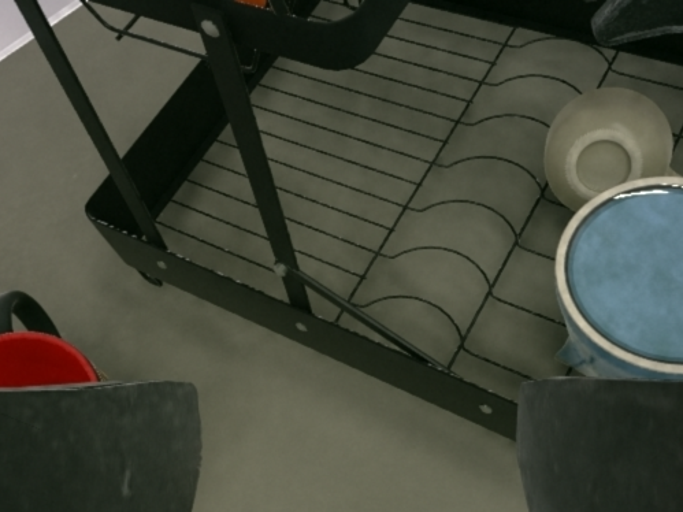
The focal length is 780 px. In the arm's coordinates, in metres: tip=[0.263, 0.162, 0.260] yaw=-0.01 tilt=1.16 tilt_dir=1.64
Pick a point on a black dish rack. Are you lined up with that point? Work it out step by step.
Black dish rack: at (160, 170)
Where the gripper would land if it went straight down: below the image
Offset right in the image ≈ -0.175 m
Offset up in the image ≈ 0.268 m
Image right, in the arm's axes = (cos(yaw), sin(yaw)) = (cos(-0.01), sin(-0.01)) = (1.000, -0.010)
Image up, in the arm's axes = (-sin(yaw), cos(yaw)) = (0.010, 1.000)
Move = offset right × image right + offset up × image up = -0.175 × (1.000, -0.010) + 0.268 × (0.010, 1.000) = (-0.172, 0.270) m
New position = tip + move = (0.263, 0.162) + (-0.172, 0.270) = (0.091, 0.432) m
Length of the move = √((-0.172)² + 0.270²) = 0.320 m
Lined up (within 0.02 m)? 0.320 ≥ 0.02, so no
